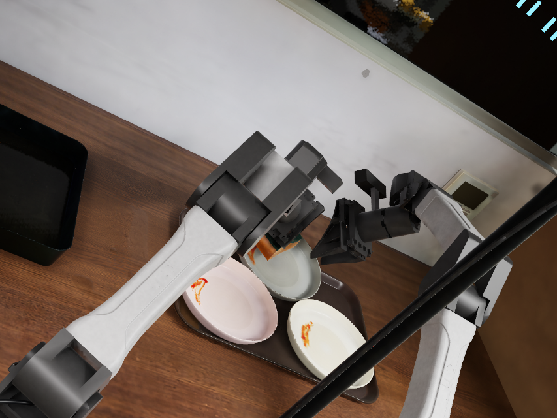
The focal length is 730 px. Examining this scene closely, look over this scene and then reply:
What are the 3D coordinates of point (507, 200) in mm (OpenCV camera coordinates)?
(535, -21, 1696)

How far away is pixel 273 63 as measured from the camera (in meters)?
1.385

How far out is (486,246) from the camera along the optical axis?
0.642m

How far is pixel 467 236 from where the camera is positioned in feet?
3.430

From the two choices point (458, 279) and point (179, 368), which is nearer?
point (458, 279)

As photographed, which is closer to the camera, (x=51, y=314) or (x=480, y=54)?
(x=51, y=314)

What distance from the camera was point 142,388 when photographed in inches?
38.19

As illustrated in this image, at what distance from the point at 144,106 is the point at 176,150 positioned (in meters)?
0.109

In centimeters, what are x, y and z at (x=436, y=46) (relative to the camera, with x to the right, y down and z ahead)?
(31.5, -32.4, 145.2)

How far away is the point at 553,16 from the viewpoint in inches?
56.83

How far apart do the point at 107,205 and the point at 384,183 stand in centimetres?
66.1

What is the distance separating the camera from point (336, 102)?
145.9 cm

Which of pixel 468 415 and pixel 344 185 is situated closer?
pixel 468 415

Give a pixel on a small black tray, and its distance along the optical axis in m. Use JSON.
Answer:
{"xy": [0, 196], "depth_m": 1.048}

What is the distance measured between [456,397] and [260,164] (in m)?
0.797

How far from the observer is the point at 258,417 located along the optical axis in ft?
3.489

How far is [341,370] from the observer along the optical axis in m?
0.709

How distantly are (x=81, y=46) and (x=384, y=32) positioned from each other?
0.571 metres
